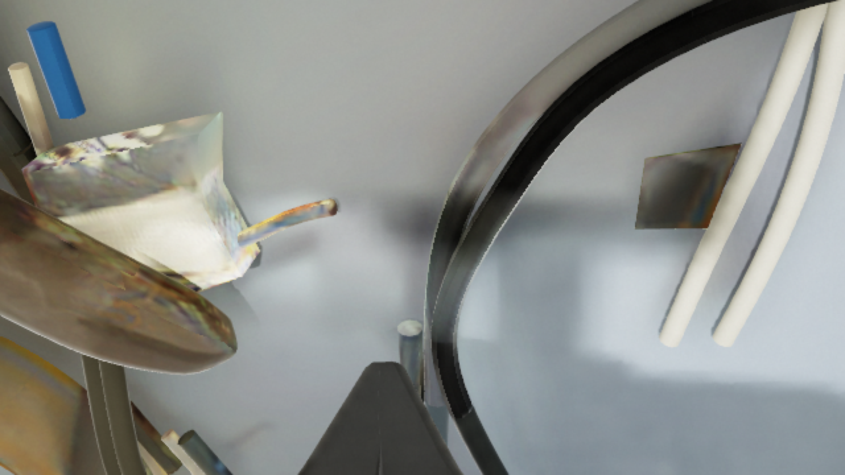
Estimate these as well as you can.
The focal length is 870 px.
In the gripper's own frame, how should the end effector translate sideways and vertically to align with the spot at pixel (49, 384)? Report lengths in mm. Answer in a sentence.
Move 59 mm left and 22 mm down.
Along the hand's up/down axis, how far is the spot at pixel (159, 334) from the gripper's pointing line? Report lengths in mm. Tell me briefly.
A correction of 7 mm up.
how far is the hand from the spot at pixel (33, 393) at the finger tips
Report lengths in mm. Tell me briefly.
About 70 mm straight-line.
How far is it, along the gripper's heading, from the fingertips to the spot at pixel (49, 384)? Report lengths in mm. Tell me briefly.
29 mm.
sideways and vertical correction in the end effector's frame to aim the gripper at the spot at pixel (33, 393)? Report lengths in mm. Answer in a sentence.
Go 61 mm left and 21 mm down.
